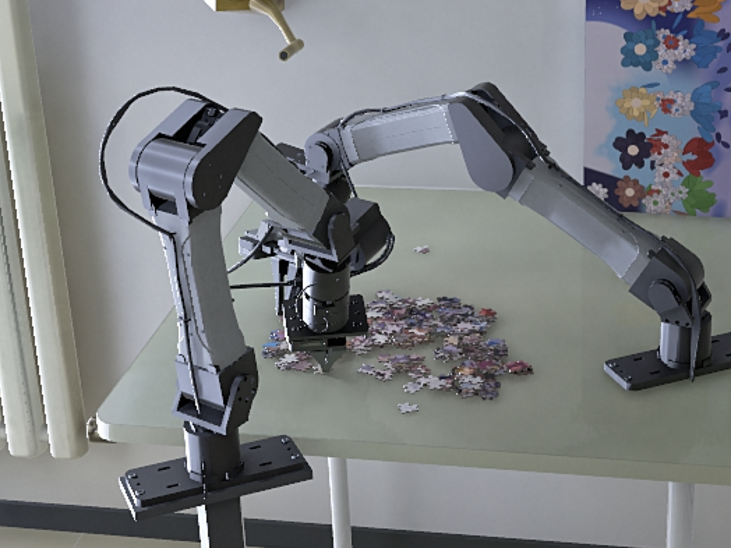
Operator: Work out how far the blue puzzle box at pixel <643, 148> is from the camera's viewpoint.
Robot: approx. 2.44 m
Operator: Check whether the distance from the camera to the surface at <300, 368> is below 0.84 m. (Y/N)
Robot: N
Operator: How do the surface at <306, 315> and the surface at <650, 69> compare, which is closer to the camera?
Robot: the surface at <306, 315>
